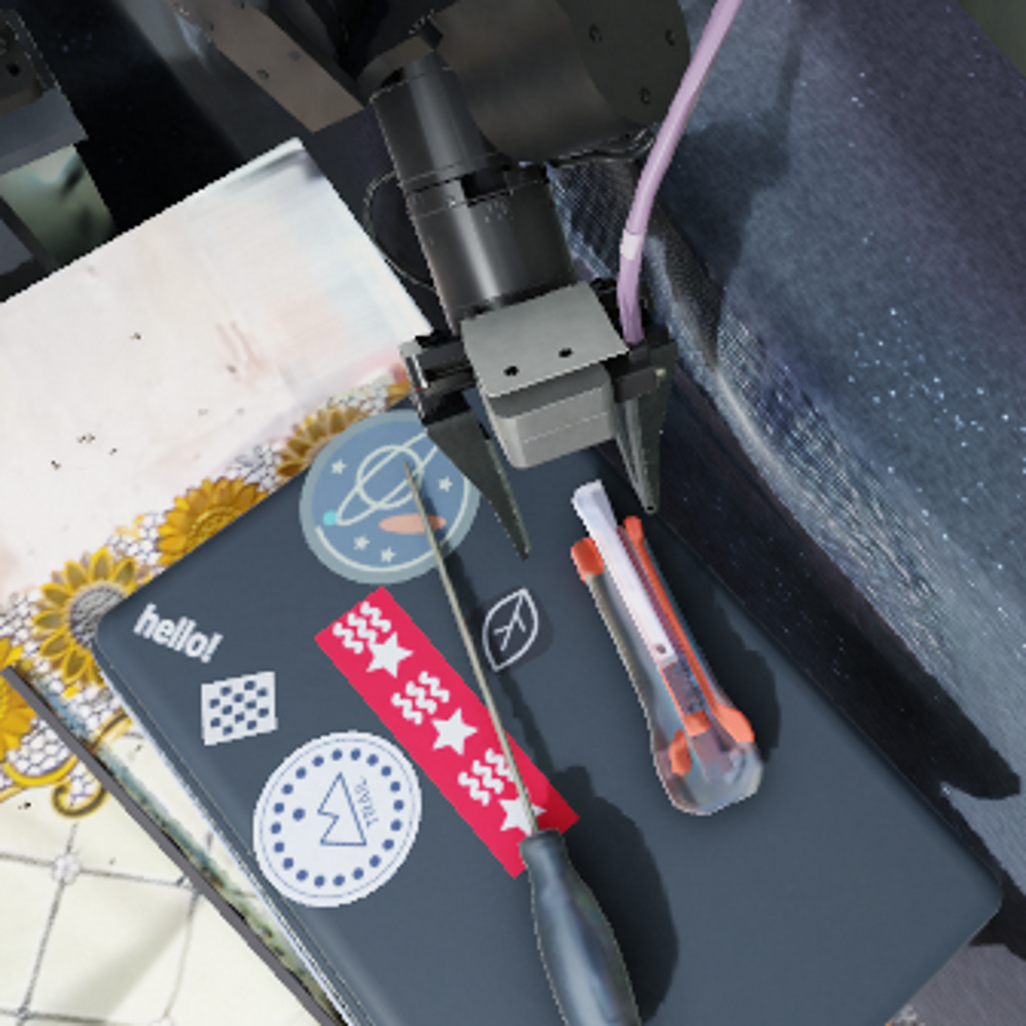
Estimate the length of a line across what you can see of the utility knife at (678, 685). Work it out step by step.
Actual span ~ 16.1 cm
Edges: (598, 482), (726, 805)
Span in the image = sqrt((726 - 598)**2 + (805 - 482)**2) = 347 px
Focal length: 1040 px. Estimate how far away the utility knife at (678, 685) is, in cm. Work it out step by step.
Distance from the camera = focal length * actual span / span in the image = 1040 * 16.1 / 347 = 48.3 cm
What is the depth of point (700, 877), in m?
0.46
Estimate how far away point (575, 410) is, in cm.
35.4
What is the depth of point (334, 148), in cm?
90.4
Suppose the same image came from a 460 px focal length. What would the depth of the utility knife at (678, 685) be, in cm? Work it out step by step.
Distance from the camera = focal length * actual span / span in the image = 460 * 16.1 / 347 = 21.3 cm
